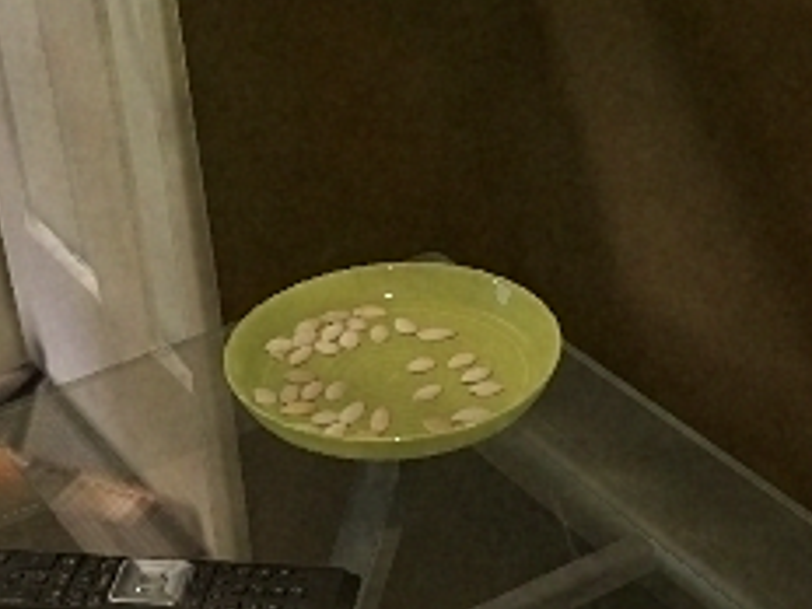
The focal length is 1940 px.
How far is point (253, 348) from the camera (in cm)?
110.4
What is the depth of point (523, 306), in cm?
110.9
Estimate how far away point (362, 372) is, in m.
1.09
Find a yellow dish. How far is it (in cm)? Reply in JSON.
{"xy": [481, 316], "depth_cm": 112.7}
